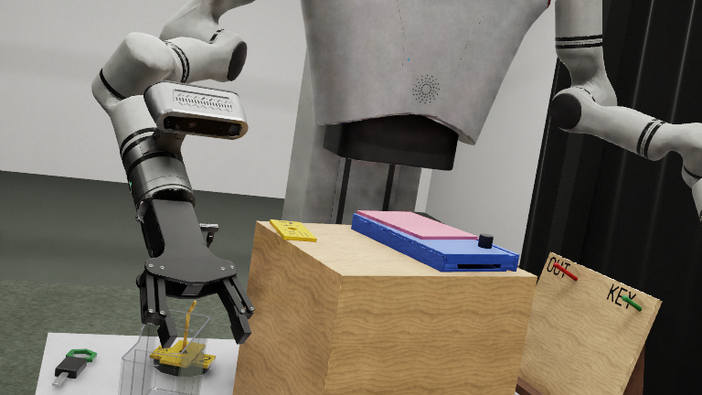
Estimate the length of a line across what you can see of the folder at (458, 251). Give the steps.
Actual span: about 16.7 cm
Endpoints: (370, 238), (518, 261)
Span in the image = sqrt((518 - 370)^2 + (261 - 238)^2) = 150 px
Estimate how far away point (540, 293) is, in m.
1.120
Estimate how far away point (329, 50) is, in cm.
105.2
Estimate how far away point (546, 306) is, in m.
1.101
